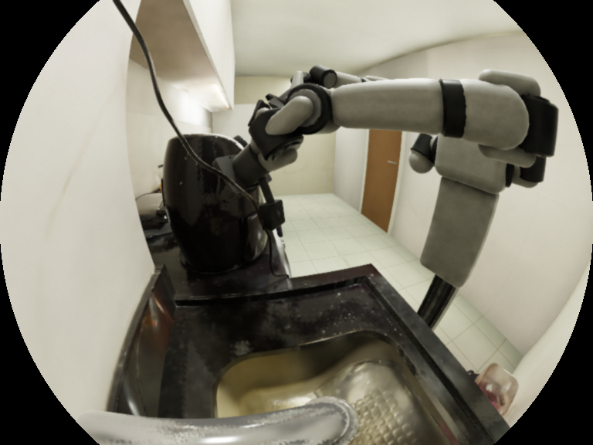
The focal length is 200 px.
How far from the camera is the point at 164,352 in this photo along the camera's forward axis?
0.253m

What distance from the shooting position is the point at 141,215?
0.598 metres

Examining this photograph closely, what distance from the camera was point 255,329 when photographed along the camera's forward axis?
341 mm

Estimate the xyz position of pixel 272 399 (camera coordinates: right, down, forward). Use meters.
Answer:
(-0.056, 0.408, 0.345)

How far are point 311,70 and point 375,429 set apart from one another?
0.855 m

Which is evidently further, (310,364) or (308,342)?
(310,364)

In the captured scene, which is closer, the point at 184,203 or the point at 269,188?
the point at 269,188

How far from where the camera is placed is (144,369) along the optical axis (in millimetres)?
179

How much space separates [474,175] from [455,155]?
68mm

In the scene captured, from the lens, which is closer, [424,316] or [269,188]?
[269,188]

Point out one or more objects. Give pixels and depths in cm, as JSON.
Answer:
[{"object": "power cord", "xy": [148, 62], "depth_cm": 8.3}]

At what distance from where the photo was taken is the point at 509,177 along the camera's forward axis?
0.850ft

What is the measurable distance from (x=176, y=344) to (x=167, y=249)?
33.9 cm

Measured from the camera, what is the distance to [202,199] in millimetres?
376

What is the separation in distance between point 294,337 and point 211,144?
39.9cm

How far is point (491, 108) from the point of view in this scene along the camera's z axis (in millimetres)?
100

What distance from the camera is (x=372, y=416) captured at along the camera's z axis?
254 millimetres

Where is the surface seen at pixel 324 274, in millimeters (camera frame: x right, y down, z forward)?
(66, 123, 468)
